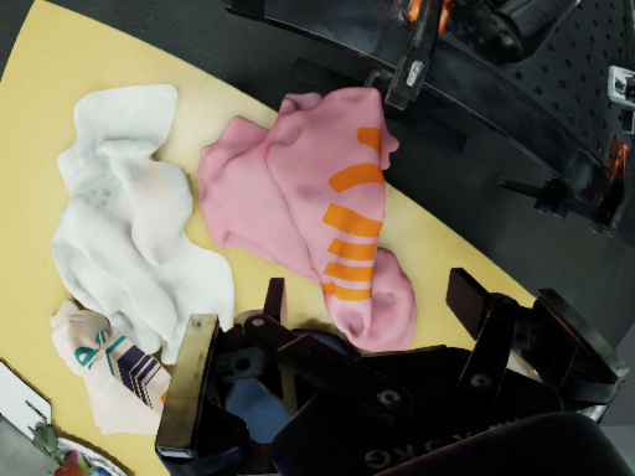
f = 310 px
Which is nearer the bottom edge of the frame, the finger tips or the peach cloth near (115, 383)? The peach cloth near (115, 383) is closer to the bottom edge than the finger tips.
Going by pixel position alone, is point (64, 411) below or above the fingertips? In the picture, point (64, 411) is below the fingertips.
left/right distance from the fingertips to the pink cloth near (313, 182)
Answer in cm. That's 2.8 cm to the left.
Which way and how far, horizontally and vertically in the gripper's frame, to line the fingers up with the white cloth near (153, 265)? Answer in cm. Go 17.7 cm to the left and 3.4 cm down.
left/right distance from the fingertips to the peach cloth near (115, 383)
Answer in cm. That's 21.3 cm to the left.
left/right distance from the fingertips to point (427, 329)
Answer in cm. That's 10.5 cm to the right.
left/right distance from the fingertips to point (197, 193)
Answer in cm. That's 13.4 cm to the left.
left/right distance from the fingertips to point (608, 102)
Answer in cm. That's 28.5 cm to the right.
